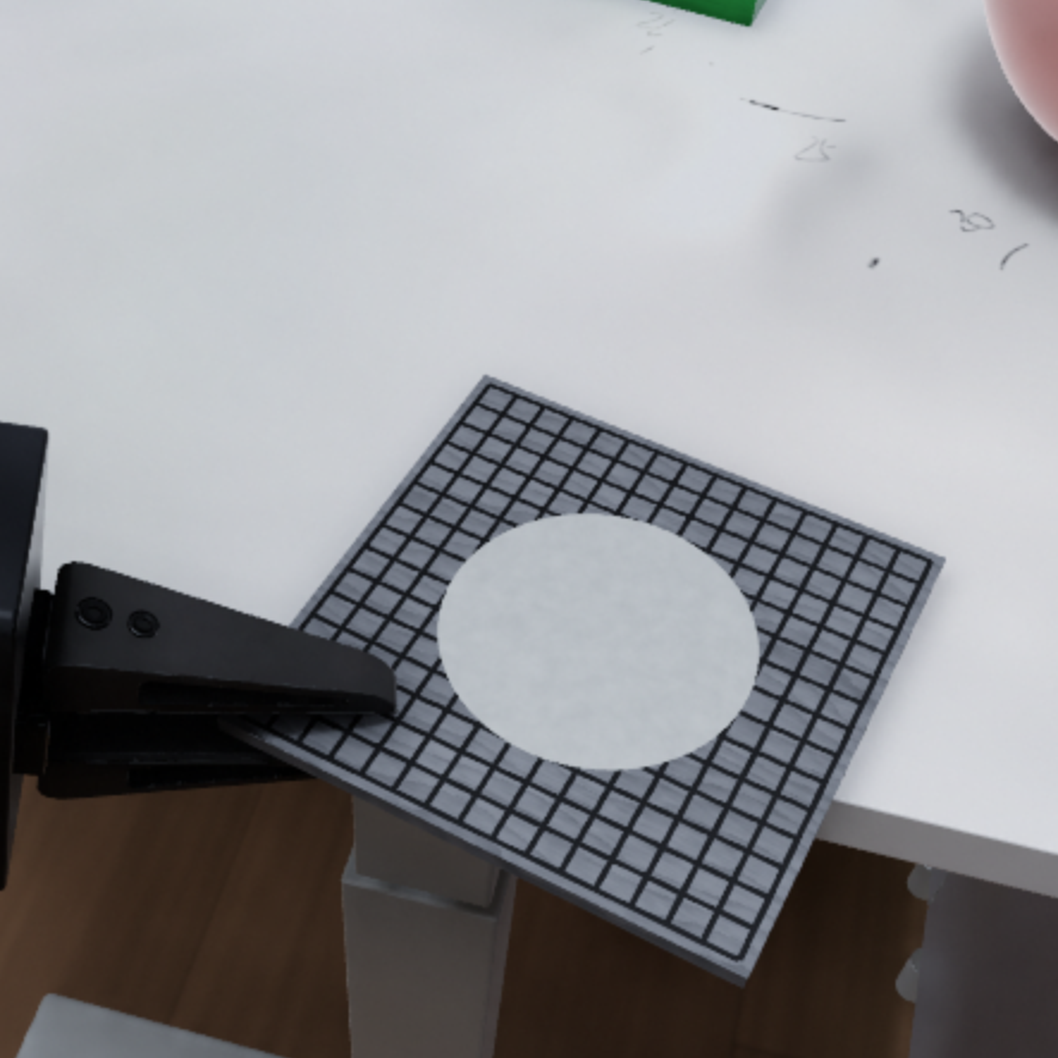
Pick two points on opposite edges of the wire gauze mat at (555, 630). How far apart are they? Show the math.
True size ≈ 12.5 cm
Edges: (361, 534), (844, 773)
Size in pixels = √((844 - 361)² + (773 - 534)²) = 539 px
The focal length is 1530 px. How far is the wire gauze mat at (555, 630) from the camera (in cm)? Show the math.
Depth = focal length · true size / size in pixels = 1530 · 12.5 / 539 = 35.5 cm
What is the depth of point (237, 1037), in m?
1.053
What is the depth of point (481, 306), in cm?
42.5
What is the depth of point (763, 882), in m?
0.317
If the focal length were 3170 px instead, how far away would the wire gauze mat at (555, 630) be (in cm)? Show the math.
Depth = focal length · true size / size in pixels = 3170 · 12.5 / 539 = 73.5 cm
